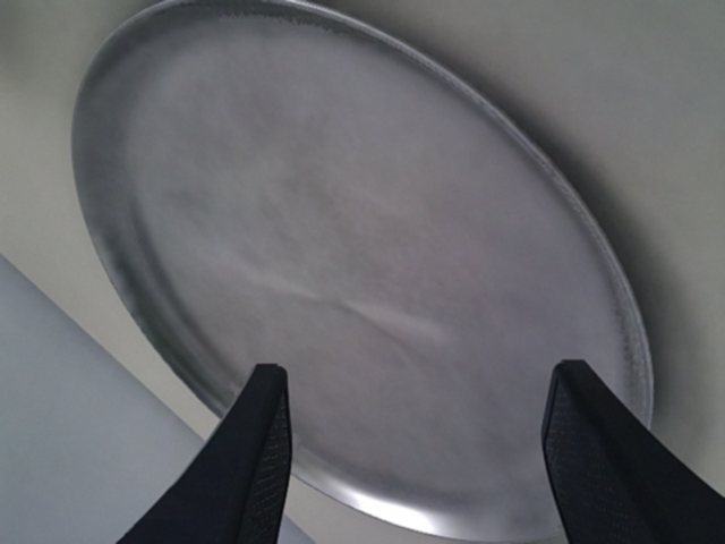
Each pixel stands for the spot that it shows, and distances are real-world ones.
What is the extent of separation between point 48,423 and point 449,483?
245 millimetres

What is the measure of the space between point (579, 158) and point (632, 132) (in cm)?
1.6

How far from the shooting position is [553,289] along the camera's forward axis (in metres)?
0.214

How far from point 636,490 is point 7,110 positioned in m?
0.331

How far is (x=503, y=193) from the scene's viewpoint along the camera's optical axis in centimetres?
20.2

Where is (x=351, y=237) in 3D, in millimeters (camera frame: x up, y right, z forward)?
(13, -4, 248)

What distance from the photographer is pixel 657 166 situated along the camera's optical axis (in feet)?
0.569

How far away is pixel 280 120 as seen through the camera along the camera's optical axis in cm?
23.2

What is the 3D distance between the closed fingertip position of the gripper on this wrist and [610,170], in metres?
0.092

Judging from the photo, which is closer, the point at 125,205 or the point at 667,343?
the point at 667,343

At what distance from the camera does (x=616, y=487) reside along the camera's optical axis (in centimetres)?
9.9

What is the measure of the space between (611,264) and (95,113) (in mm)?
210

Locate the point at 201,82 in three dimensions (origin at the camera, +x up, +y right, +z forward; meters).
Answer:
(0.069, -0.059, 0.242)

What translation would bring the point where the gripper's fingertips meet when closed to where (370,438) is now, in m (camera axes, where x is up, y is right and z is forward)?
(-0.054, -0.007, 0.191)

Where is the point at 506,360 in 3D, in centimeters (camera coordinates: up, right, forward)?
(-3.3, 5.3, 24.4)

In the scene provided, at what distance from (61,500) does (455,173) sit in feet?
1.030

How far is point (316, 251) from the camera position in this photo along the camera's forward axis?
26.4 cm

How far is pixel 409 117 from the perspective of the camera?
0.204 metres

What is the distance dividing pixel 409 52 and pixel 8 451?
0.340 meters

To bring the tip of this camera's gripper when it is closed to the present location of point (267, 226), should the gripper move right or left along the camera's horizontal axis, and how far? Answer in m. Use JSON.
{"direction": "left", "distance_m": 0.049}

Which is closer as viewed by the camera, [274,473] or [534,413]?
[274,473]

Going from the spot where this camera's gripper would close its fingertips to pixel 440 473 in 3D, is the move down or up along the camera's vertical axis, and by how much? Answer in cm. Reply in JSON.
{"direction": "down", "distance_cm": 6.7}

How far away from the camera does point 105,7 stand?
24.6 centimetres

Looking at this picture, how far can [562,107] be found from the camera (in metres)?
0.177

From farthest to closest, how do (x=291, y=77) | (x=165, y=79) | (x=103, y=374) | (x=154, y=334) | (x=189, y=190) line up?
1. (x=103, y=374)
2. (x=154, y=334)
3. (x=189, y=190)
4. (x=165, y=79)
5. (x=291, y=77)

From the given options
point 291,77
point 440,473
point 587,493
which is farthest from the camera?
point 440,473

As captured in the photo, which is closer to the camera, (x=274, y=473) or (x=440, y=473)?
(x=274, y=473)
